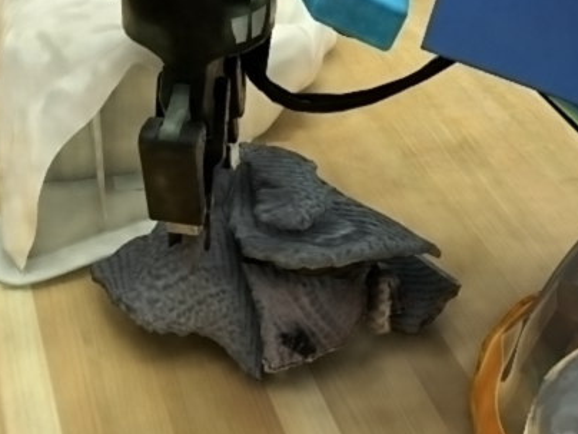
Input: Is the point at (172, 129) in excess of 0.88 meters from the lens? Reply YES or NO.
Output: NO
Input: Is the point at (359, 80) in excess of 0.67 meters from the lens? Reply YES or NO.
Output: YES
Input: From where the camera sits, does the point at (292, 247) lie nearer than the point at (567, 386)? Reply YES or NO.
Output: NO
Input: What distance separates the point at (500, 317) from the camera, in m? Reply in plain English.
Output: Along the camera's viewing axis, the point at (500, 317) is 0.629 meters out.
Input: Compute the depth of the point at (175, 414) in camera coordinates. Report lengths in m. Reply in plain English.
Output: The point at (175, 414) lies at roughly 0.559 meters from the camera.
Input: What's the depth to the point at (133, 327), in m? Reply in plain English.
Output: Judging by eye, the point at (133, 327) is 0.610 meters from the camera.
